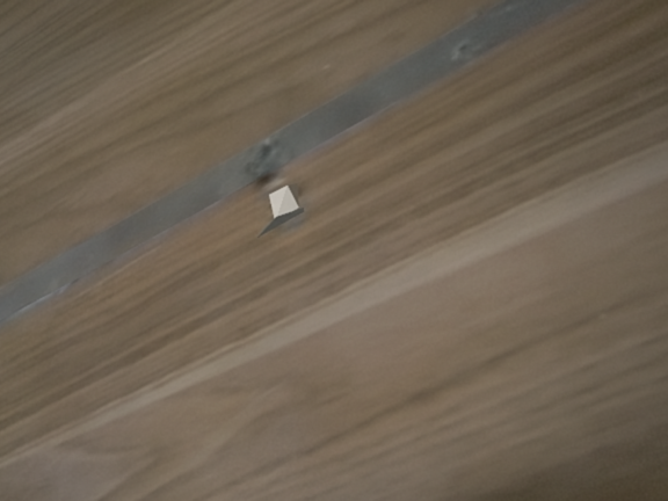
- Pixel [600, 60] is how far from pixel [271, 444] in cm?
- About 16.4 cm.
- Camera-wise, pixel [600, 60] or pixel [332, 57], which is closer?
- Pixel [600, 60].
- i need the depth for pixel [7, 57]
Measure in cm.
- About 53.0 cm.
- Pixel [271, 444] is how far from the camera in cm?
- About 32.0 cm.
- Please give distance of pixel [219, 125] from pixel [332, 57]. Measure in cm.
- About 5.7 cm.
